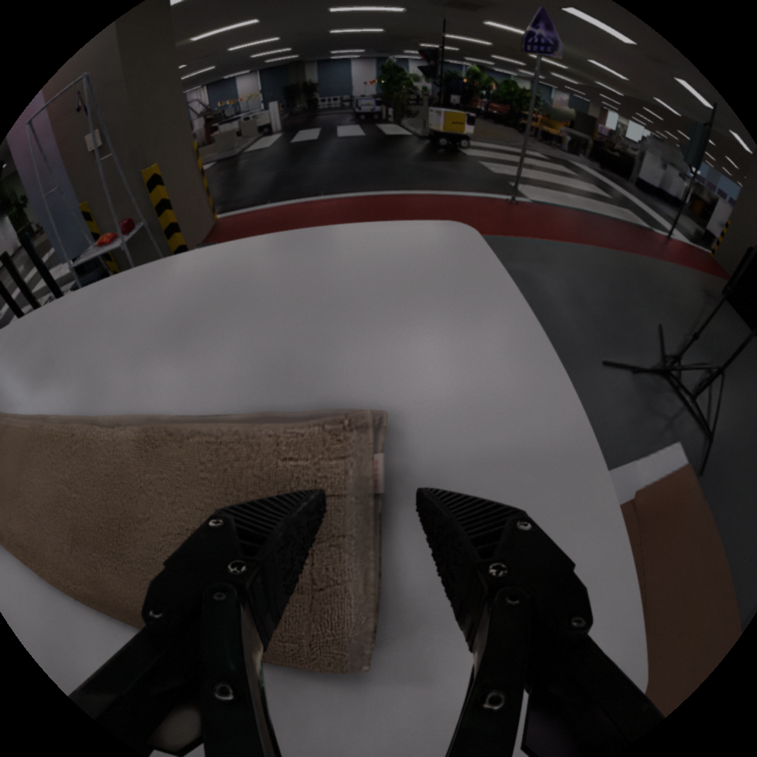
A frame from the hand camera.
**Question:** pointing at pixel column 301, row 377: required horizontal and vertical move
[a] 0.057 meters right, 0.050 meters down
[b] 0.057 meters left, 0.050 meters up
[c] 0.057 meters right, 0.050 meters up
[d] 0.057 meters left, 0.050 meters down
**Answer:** b

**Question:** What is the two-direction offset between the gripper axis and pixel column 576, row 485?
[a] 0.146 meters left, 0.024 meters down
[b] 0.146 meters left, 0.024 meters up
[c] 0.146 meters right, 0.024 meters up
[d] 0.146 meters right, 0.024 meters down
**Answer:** d

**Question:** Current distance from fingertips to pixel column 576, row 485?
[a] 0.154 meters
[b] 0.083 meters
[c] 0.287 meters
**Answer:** a

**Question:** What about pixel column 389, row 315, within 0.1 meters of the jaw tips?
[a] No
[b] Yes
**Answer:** a

